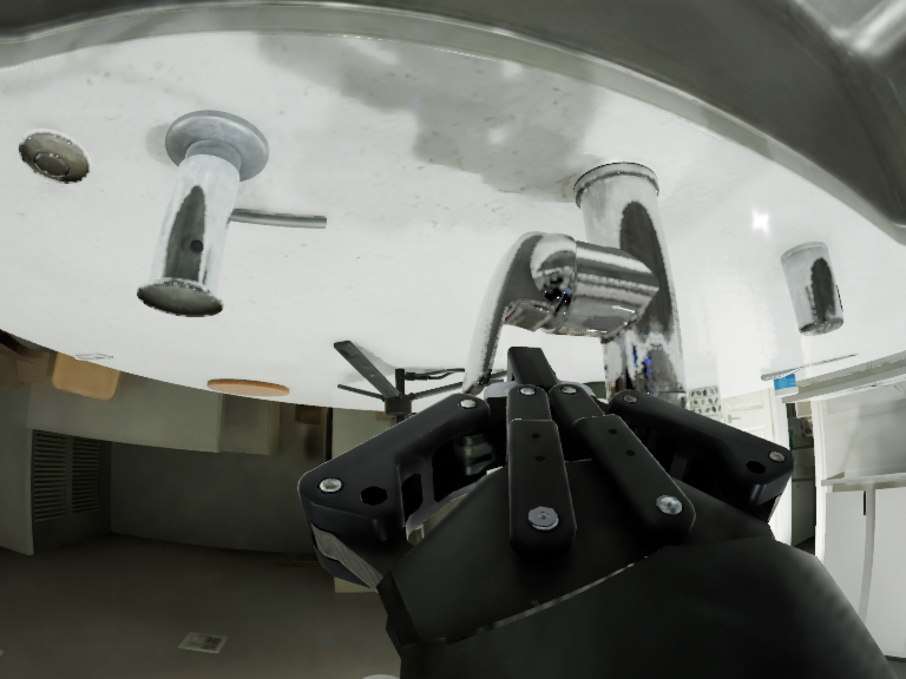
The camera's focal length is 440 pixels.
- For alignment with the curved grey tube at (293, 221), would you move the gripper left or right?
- Left.
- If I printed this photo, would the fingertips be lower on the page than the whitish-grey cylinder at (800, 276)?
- Yes.
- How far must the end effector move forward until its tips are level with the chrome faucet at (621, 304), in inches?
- Approximately 0.4 in.
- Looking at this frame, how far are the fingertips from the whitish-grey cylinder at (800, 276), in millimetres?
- Approximately 264 mm.
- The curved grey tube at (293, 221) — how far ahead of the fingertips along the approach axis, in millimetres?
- Approximately 90 mm.
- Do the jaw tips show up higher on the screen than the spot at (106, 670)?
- Yes.
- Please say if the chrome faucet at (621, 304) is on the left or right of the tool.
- Right.
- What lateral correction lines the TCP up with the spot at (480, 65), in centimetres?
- Left: 1.7 cm.
